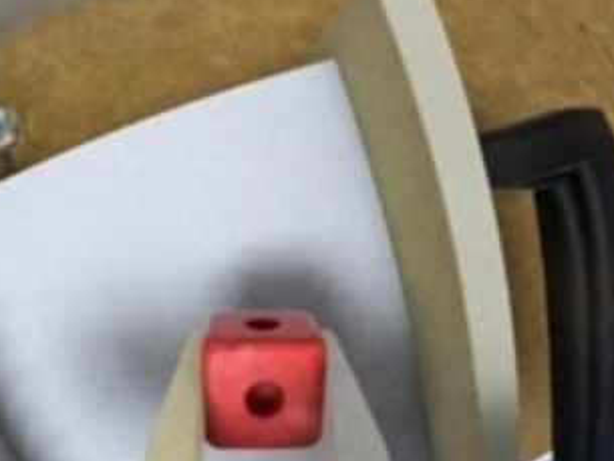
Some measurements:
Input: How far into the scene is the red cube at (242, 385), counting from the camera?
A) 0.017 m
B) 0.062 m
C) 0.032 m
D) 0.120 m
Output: D
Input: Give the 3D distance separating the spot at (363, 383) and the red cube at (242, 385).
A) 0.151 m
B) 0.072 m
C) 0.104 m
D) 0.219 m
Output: C
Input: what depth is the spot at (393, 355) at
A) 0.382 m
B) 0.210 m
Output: B
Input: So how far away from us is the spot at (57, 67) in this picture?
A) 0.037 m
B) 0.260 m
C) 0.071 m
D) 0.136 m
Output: B
